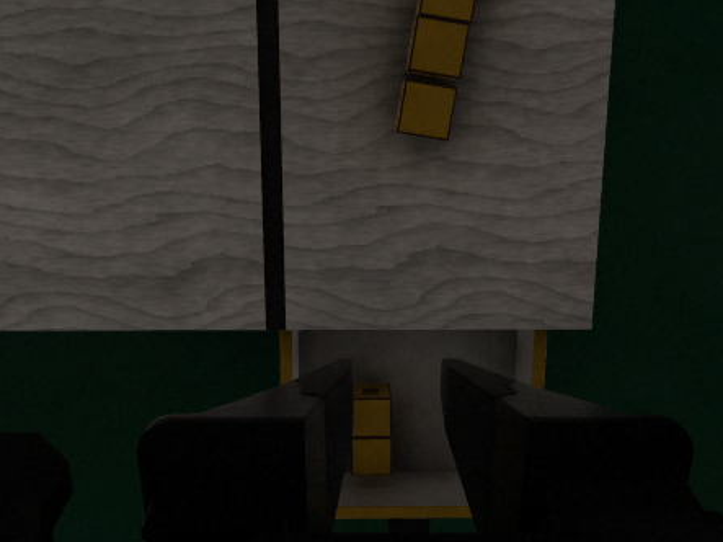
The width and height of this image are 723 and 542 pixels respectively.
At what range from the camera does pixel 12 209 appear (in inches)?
8.84

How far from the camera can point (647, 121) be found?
0.310m

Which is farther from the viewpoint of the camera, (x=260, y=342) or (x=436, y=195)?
(x=260, y=342)

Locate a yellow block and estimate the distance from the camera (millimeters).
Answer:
(368,462), 264 millimeters

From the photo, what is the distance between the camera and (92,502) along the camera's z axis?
13.53 inches

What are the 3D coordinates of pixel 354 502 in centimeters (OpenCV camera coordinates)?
(-0.2, 7.7, 26.0)

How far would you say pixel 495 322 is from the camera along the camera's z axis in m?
0.233

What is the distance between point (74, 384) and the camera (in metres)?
0.332

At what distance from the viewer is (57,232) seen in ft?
0.742

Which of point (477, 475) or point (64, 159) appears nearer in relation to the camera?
point (477, 475)

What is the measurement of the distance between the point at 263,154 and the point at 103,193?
0.047 metres

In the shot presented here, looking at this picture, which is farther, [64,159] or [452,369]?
[64,159]

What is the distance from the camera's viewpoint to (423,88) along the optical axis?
0.205 m

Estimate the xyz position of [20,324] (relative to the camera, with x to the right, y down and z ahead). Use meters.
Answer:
(-0.102, 0.016, 0.232)

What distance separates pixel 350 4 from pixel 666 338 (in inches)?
8.01

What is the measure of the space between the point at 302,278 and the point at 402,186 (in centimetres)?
4.0

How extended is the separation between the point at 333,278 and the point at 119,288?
0.063m

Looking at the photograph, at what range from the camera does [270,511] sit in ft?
0.435
